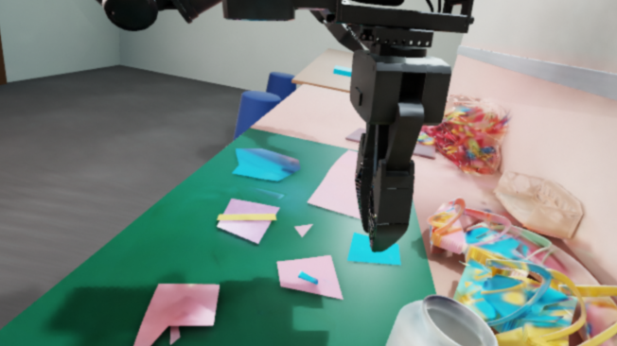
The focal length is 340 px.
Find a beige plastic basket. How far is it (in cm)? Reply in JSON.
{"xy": [543, 216], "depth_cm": 58.3}
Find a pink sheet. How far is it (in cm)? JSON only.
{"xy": [258, 228], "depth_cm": 46.7}
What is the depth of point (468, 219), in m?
0.54
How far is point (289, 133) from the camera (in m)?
0.88
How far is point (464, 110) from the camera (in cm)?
110.1
